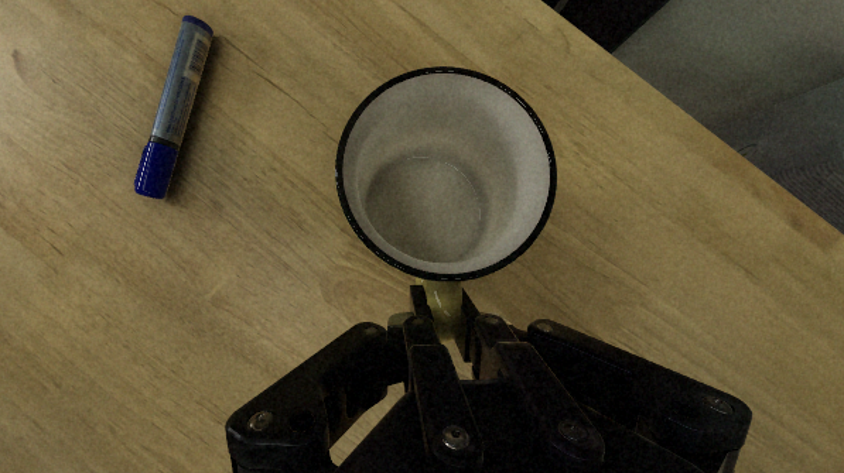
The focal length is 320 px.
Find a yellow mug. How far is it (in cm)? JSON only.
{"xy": [461, 205], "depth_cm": 21.7}
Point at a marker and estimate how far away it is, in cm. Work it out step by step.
Pixel: (167, 129)
Opposite edges: (163, 145), (199, 19)
Apparent size = sqrt((199 - 163)**2 + (145 - 19)**2) = 131 px
Real size ~ 8.9 cm
Depth = focal length * real size / apparent size = 320 * 8.9 / 131 = 21.7 cm
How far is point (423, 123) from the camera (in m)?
0.180
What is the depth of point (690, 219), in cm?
23.5
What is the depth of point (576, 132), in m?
0.237
